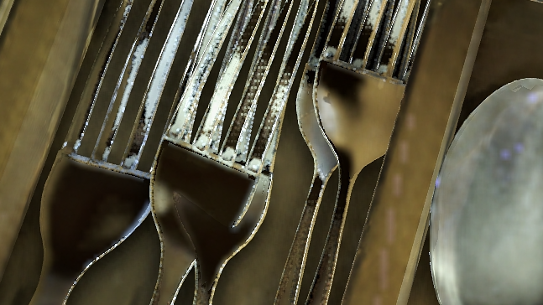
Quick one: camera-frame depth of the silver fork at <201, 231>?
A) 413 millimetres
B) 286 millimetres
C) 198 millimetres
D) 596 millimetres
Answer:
A
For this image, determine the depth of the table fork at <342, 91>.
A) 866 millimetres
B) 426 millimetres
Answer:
B
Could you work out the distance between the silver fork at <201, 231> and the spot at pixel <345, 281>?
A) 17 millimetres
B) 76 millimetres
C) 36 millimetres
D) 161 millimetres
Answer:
C
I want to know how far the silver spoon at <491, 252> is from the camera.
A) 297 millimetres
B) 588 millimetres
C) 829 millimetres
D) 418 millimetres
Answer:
D
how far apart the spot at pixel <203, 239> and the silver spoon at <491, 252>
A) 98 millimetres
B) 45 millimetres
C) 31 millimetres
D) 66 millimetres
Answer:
D
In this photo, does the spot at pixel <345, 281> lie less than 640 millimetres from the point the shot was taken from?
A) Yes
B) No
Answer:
A
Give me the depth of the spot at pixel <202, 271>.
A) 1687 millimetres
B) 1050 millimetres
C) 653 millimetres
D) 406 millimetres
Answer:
D
